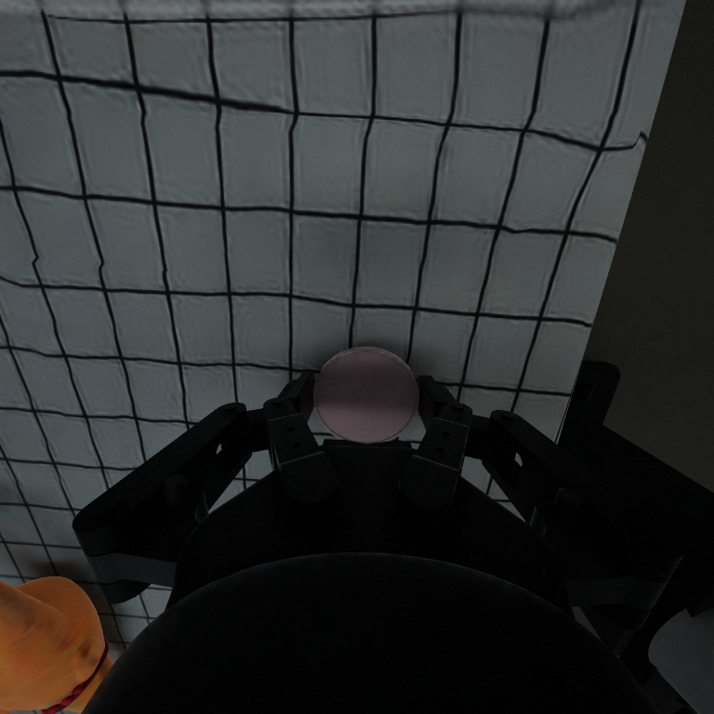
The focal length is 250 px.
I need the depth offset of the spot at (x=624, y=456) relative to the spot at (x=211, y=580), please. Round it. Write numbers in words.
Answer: Twelve inches
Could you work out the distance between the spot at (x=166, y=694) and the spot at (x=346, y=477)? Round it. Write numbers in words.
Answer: Two inches
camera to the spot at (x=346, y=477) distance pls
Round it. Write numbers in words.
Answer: Three inches
